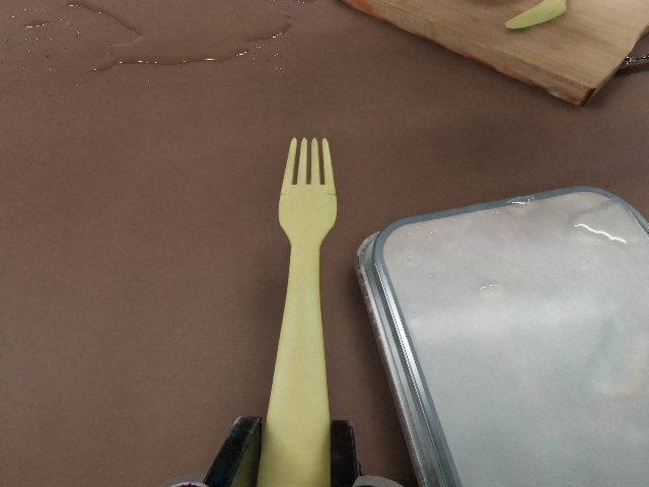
how far forward along the approach axis is the yellow knife at column 521, row 20 relative to the finger tips
Options: 4 inches | 8 inches | 27 inches | 14 inches
8 inches
what's the side-to-side gap from the fingers to the yellow knife at column 521, row 20
Options: 7 inches right | 7 inches left
7 inches right
To aim at the yellow knife at column 521, row 20, must I shift up or down in what my camera sees?
Options: down | up
up
